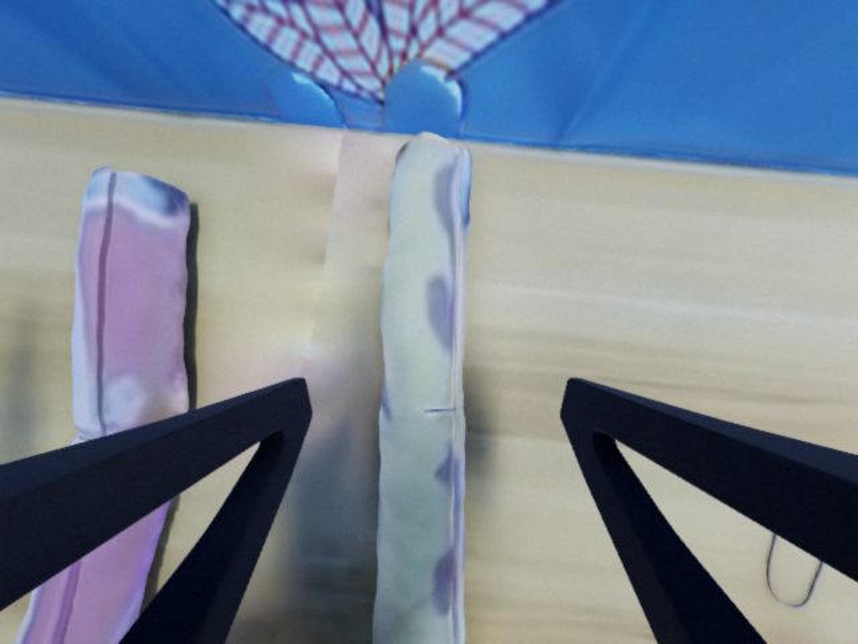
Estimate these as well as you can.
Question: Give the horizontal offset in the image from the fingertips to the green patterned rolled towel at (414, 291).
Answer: Left: 0.009 m.

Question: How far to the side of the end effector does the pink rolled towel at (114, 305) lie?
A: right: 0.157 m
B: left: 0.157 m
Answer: B: left: 0.157 m

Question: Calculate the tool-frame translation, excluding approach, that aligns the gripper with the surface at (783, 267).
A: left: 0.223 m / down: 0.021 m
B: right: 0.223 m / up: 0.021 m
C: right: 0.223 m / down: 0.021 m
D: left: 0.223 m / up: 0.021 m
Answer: B: right: 0.223 m / up: 0.021 m

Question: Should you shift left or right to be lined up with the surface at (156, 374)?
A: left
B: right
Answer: A: left

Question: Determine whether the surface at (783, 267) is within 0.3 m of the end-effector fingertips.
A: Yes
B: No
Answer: A: Yes

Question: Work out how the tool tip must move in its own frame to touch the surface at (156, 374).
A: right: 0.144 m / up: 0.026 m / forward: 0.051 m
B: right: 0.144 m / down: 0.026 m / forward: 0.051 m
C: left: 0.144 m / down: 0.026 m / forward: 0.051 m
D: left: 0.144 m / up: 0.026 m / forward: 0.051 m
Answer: C: left: 0.144 m / down: 0.026 m / forward: 0.051 m

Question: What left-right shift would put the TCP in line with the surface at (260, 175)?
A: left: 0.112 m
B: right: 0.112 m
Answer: A: left: 0.112 m

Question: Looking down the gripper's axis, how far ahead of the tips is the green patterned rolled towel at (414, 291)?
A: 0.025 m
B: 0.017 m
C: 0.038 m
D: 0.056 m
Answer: D: 0.056 m

